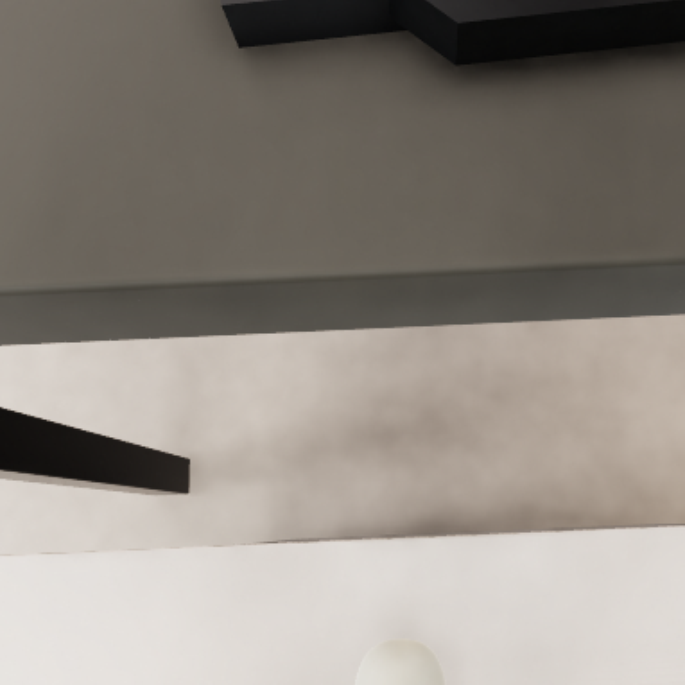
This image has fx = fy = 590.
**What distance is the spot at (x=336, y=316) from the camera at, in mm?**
121 mm

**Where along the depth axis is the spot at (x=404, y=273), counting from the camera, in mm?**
102 mm

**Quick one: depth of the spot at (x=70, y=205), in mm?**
115 mm

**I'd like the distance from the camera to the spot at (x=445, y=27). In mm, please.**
103 mm

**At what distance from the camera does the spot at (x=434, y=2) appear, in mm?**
102 mm

